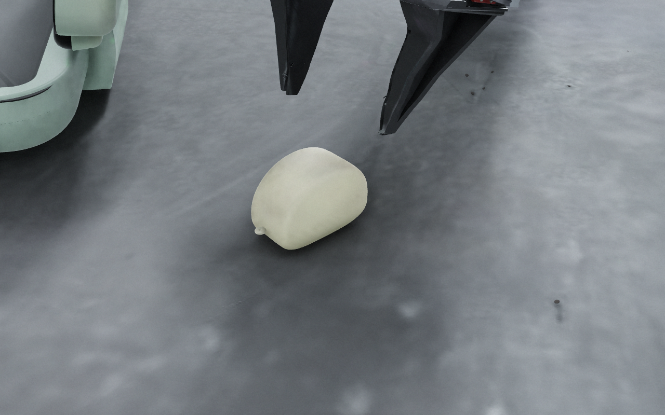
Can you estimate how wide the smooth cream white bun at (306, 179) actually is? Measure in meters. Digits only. 0.065
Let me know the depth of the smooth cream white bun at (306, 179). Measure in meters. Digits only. 0.540
